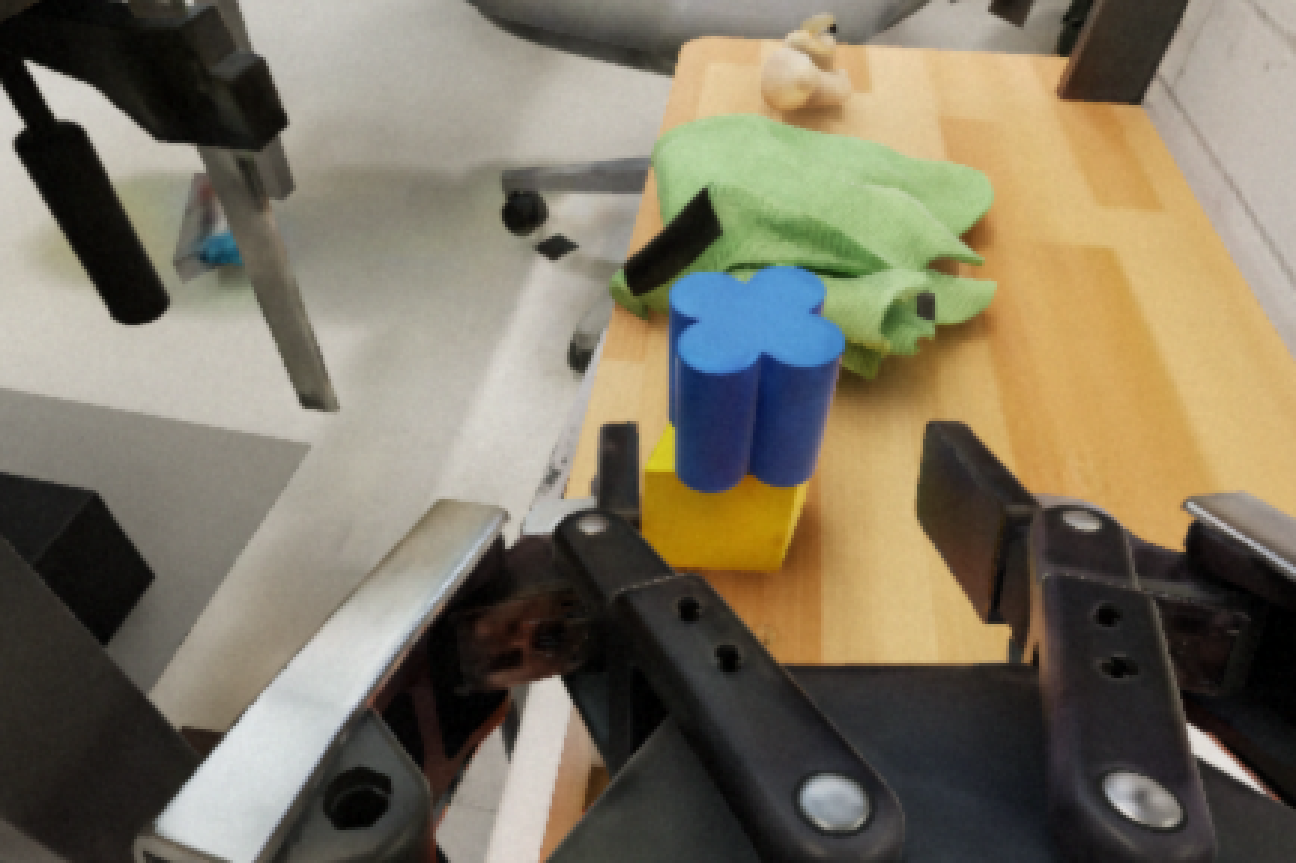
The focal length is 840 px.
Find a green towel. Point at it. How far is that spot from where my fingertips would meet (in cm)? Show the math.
Where the fingertips would meet: at (776, 458), depth ≈ 17.1 cm
Green towel: at (816, 198), depth ≈ 30.1 cm
Ahead = object depth − fingertip depth = 30.1 − 17.1 = 13.0 cm
Right of the fingertips ≈ 3.8 cm
Down from the fingertips ≈ -8.4 cm
Straight-line distance = √(ahead² + right² + down²) = √(13.0² + 3.8² + (-8.4)²) = 15.9 cm
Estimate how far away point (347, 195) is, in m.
1.436
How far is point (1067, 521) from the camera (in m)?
0.120
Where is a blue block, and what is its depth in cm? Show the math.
Location: (751, 413)
Opposite edges: (756, 271), (756, 477)
Span in the image = 477 − 271 = 206 px
True span ≈ 4.9 cm
Depth = focal length × true span ÷ span in the image = 840 × 4.9 ÷ 206 = 20.0 cm
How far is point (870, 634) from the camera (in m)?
0.221
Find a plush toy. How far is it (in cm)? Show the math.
Location: (801, 52)
Opposite edges: (792, 33), (811, 107)
Span in the image = √((811 − 792)² + (107 − 33)²) = 76 px
True span ≈ 3.7 cm
Depth = focal length × true span ÷ span in the image = 840 × 3.7 ÷ 76 = 40.9 cm
